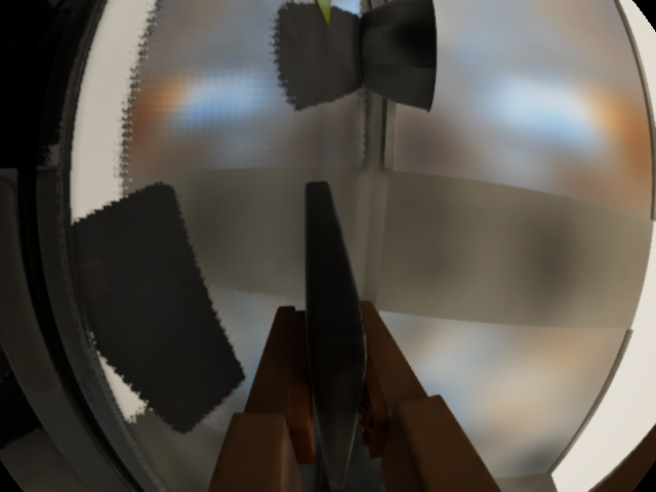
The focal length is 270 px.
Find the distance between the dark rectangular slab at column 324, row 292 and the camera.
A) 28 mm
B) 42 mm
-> B
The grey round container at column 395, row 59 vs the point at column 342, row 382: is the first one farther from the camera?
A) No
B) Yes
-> B
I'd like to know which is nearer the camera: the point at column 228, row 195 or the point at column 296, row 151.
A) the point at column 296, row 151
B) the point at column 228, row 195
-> B
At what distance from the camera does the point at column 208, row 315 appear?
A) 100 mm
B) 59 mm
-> A
